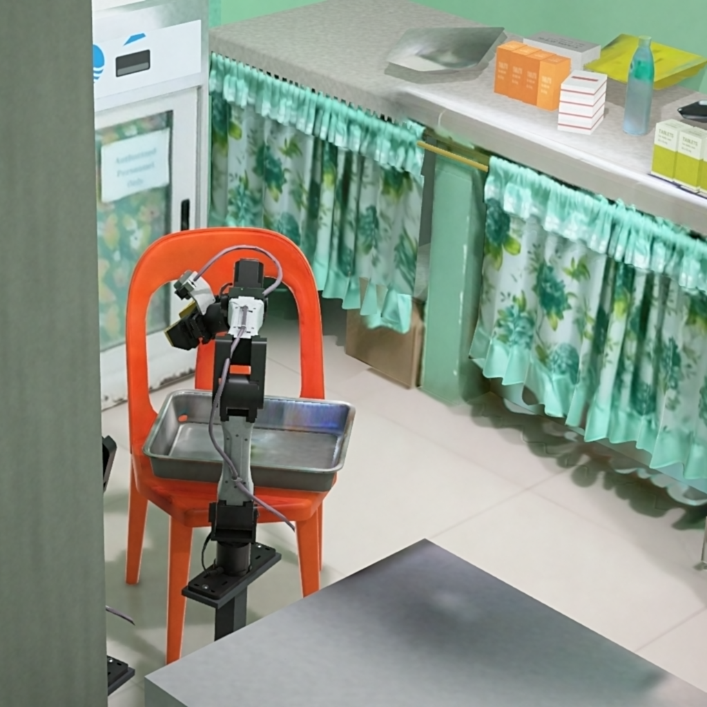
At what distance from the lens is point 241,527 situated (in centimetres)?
362.0

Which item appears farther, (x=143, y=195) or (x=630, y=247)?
(x=143, y=195)

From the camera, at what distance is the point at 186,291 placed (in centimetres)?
376.1

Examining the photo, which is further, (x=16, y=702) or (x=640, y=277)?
(x=640, y=277)

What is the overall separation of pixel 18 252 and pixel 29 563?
0.44m

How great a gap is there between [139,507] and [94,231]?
1.73 m

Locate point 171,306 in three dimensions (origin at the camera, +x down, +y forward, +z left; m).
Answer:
(-0.118, 5.061, 0.460)

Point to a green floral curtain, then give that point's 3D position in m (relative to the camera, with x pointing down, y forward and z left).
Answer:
[620, 281], at (-0.163, 4.530, -0.604)

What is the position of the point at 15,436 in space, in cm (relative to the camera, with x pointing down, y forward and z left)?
(10.5, 252.9, 42.7)

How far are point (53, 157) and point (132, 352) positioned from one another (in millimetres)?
1670

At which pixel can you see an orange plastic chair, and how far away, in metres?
[175,246], 4.084 metres

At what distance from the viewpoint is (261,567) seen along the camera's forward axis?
3.69 m

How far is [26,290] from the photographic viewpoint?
2.46 meters

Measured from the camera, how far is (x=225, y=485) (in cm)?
357.5

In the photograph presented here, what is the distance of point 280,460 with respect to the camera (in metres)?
4.02

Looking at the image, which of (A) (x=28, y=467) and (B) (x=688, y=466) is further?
(B) (x=688, y=466)

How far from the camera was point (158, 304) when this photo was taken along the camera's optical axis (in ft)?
16.49

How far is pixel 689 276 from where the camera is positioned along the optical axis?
4.37 meters

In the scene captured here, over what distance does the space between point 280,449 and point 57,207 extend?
5.478 ft
